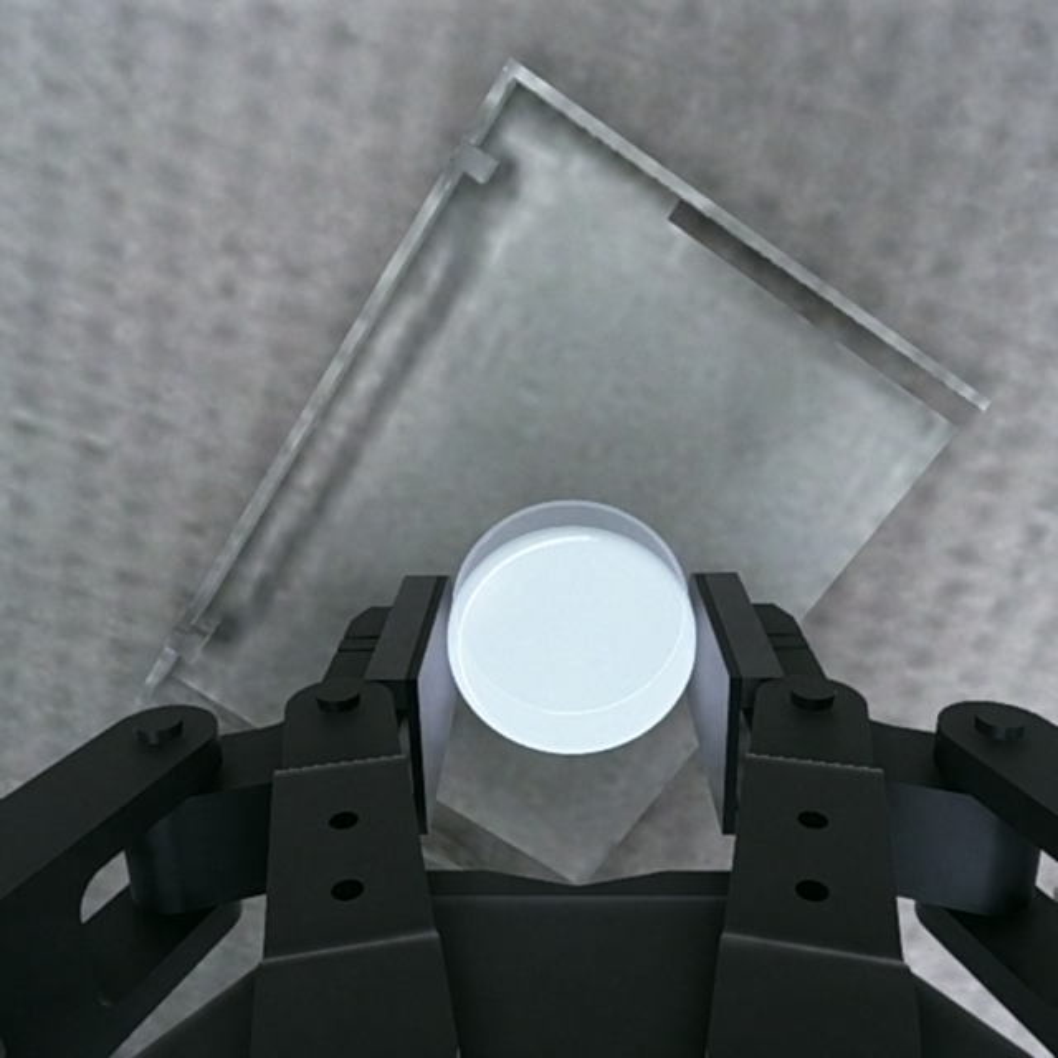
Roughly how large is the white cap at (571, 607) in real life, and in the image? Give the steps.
Real size: about 3.8 cm
Endpoints: (571, 501), (571, 753)
Size in pixels = 753 - 501 = 252 px
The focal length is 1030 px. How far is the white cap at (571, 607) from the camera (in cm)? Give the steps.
Distance from the camera = focal length * real size / size in pixels = 1030 * 3.8 / 252 = 15.5 cm
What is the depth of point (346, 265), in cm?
18.6
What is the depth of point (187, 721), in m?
0.112
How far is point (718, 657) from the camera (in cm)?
12.9
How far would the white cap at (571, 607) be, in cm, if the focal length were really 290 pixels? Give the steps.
Distance from the camera = focal length * real size / size in pixels = 290 * 3.8 / 252 = 4.4 cm
